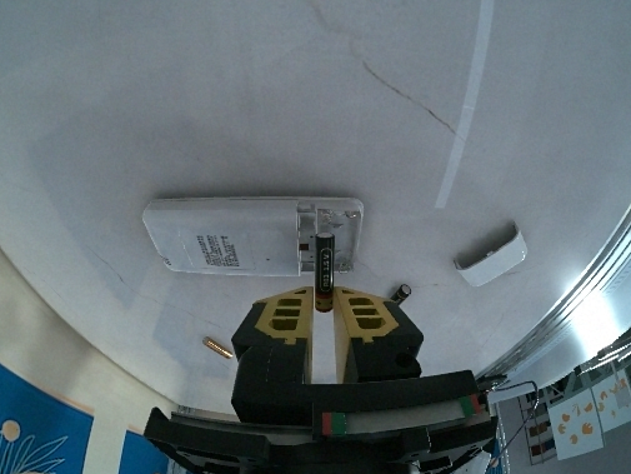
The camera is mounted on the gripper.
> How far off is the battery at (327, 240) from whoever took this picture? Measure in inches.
around 5.4 in
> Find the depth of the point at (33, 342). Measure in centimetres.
around 24.6 cm
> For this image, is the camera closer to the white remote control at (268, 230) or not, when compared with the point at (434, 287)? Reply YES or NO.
YES
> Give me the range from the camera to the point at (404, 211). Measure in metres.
around 0.158 m
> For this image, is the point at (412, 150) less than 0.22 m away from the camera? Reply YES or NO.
YES
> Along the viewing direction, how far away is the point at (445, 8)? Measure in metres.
around 0.080 m
